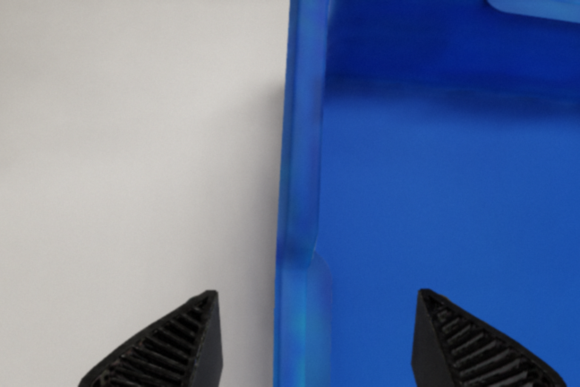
Which is closer to your fingertips, point (498, 76) or point (215, 262)?
point (215, 262)
Approach-axis distance from fingertips to point (2, 28), please. I need it in cm. A rough figure will do. Just the number.
13
Relative to the gripper, is point (2, 28) on the left? Write 1 for yes and 0 for no.
1
